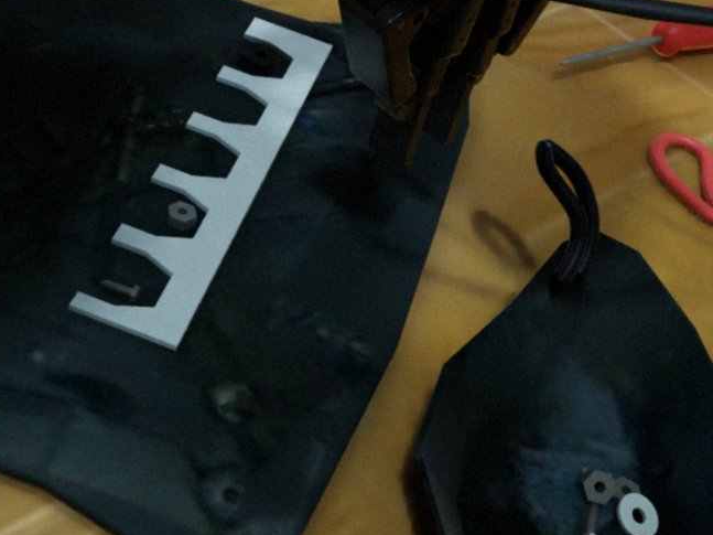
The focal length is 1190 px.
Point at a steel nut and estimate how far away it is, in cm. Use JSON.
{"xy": [606, 495], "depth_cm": 50.3}
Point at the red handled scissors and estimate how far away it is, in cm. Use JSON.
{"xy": [705, 177], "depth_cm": 71.5}
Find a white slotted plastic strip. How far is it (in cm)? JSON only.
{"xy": [176, 260], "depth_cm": 54.4}
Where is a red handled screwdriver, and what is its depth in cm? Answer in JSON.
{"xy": [665, 44], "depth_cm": 81.4}
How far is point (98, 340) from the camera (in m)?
0.504
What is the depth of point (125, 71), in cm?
65.1
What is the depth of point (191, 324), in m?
0.523
